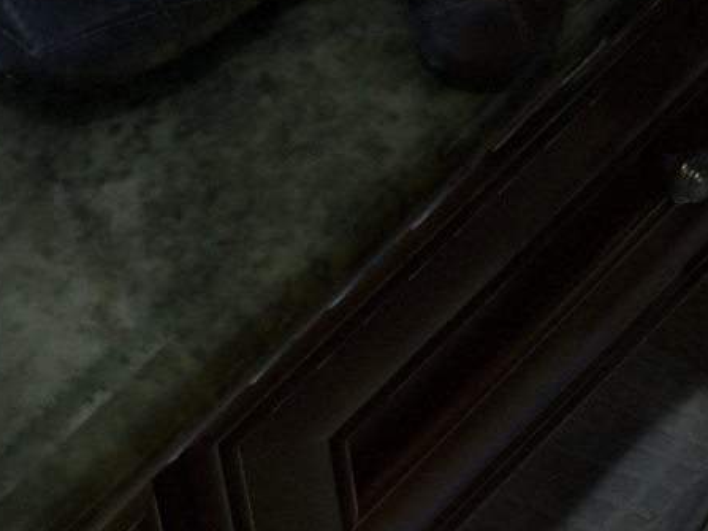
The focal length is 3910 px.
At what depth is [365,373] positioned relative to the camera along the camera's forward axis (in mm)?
1165

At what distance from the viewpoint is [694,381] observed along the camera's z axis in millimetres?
1406

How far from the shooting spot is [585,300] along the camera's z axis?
1.263m

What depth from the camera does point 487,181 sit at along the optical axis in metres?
1.168

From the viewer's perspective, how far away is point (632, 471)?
4.497 feet
